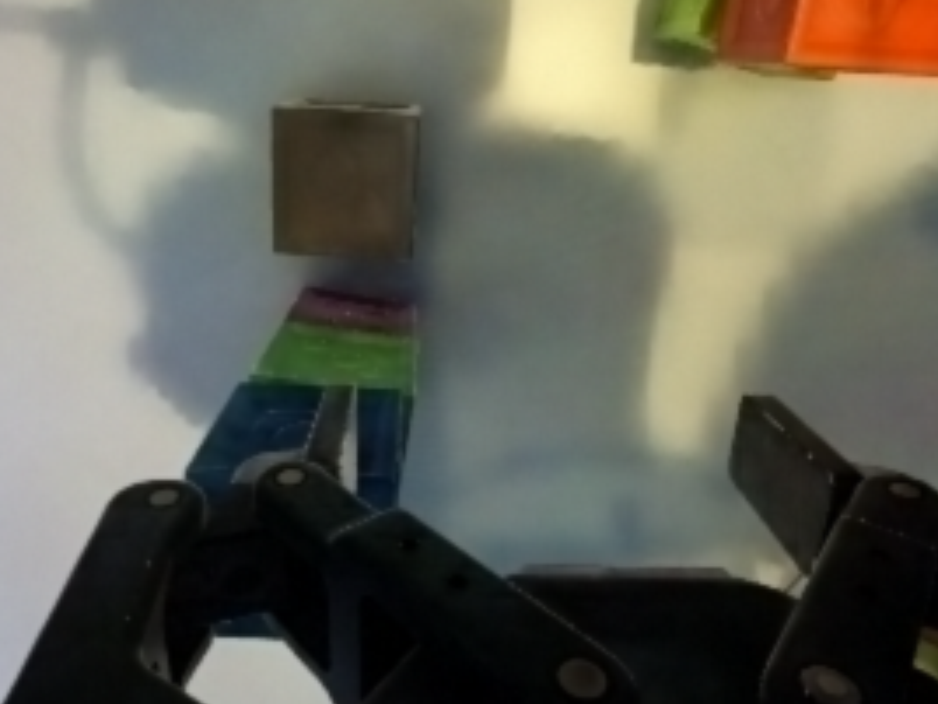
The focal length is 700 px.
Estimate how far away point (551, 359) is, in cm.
34.3
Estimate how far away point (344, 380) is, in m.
0.24
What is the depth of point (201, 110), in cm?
30.4
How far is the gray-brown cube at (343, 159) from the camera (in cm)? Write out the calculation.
True size ~ 5.6 cm
Opposite edges: (338, 255), (346, 102)
Apparent size = sqrt((346 - 338)**2 + (255 - 102)**2) = 153 px
Distance = focal length * true size / apparent size = 700 * 5.6 / 153 = 25.6 cm
